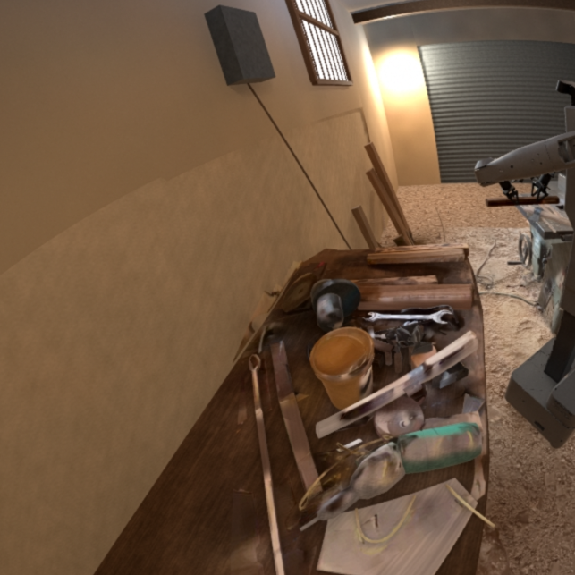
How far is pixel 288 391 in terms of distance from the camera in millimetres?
935

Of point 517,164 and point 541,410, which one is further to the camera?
point 541,410

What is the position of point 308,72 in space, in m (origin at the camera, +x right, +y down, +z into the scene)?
(0.138, -1.420, 1.751)

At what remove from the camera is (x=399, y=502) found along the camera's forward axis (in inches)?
22.52

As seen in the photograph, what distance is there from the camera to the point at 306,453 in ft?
2.439

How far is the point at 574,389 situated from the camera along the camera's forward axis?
3.237 feet

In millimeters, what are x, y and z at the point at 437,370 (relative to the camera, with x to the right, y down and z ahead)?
(399, 220, 752)

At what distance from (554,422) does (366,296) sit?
1.207 metres

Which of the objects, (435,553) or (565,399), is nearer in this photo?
(435,553)

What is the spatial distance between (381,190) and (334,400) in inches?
101.67

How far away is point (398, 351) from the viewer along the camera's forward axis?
2.888 ft

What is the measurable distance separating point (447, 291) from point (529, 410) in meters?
0.990

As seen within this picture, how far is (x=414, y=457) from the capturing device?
588 mm

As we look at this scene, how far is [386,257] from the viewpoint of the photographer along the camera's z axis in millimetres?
1360

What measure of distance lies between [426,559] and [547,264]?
224.6cm

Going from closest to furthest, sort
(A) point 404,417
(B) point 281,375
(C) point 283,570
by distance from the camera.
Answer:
1. (C) point 283,570
2. (A) point 404,417
3. (B) point 281,375

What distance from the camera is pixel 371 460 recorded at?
0.618 metres

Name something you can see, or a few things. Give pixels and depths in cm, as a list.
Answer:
- stacked brown wooden planks (420,297): 104.7 cm
- green cylinder (464,435): 57.6 cm
- wooden handle blank (503,201): 134.9 cm
- wooden board (410,561): 44.7 cm
